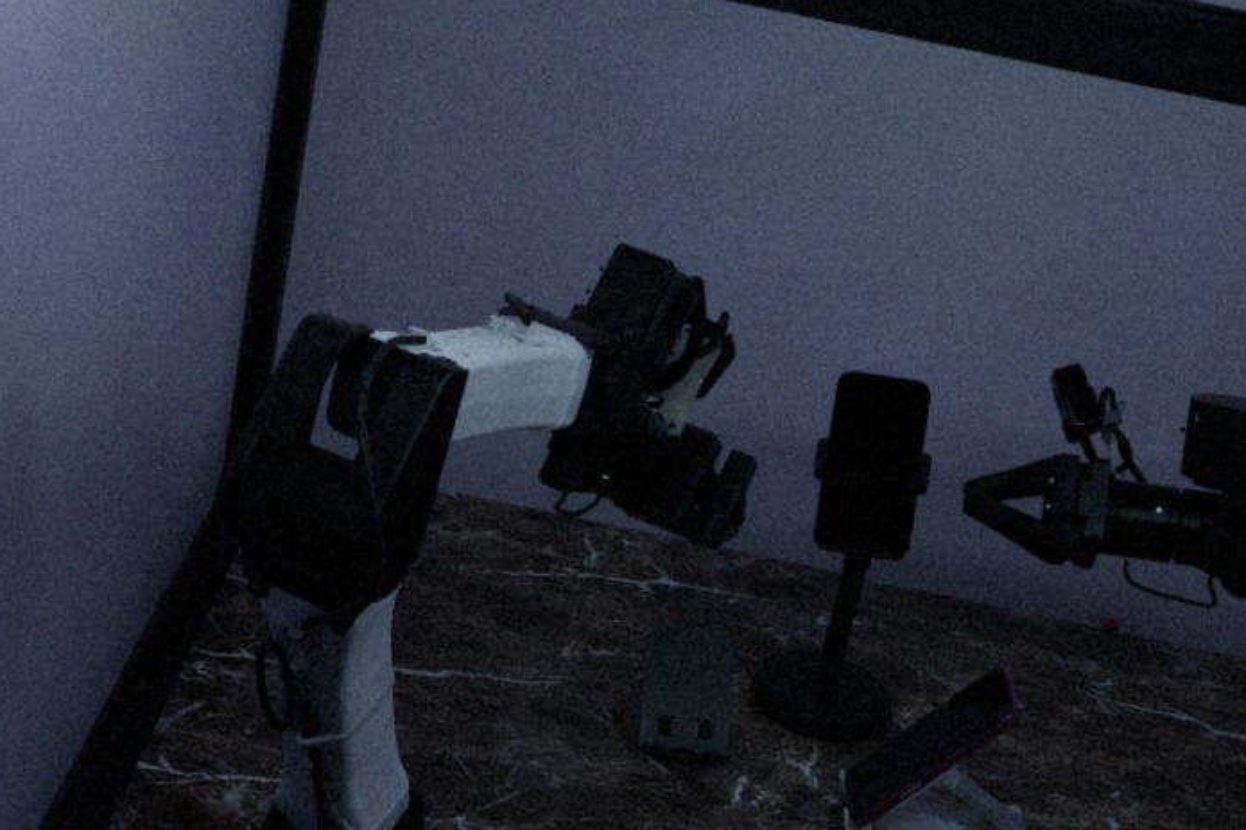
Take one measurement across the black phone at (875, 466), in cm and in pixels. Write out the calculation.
True size ≈ 6.9 cm
Edge pixels: (826, 459), (917, 472)
Apparent size = √((917 - 826)² + (472 - 459)²) = 92 px
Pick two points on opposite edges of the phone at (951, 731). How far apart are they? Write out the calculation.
True size ≈ 15.0 cm
Edge pixels: (848, 804), (1014, 688)
Apparent size = √((1014 - 848)² + (804 - 688)²) = 203 px
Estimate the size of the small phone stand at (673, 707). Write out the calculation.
True size ≈ 10.2 cm
Edge pixels: (673, 624), (673, 761)
Apparent size = 761 - 624 = 137 px
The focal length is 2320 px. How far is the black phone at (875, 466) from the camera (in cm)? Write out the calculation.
Distance = focal length × true size / apparent size = 2320 × 6.9 / 92 = 174.0 cm
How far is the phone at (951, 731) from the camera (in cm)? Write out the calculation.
Distance = focal length × true size / apparent size = 2320 × 15.0 / 203 = 171.4 cm
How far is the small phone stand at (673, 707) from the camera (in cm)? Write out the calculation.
Distance = focal length × true size / apparent size = 2320 × 10.2 / 137 = 172.7 cm
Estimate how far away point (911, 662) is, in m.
1.940
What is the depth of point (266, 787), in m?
1.607
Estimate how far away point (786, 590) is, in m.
2.017
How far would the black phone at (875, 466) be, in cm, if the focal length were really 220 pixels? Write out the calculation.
Distance = focal length × true size / apparent size = 220 × 6.9 / 92 = 16.5 cm
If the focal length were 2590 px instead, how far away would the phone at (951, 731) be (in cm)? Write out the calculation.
Distance = focal length × true size / apparent size = 2590 × 15.0 / 203 = 191.4 cm
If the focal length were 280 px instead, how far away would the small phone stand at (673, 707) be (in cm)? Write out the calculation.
Distance = focal length × true size / apparent size = 280 × 10.2 / 137 = 20.8 cm
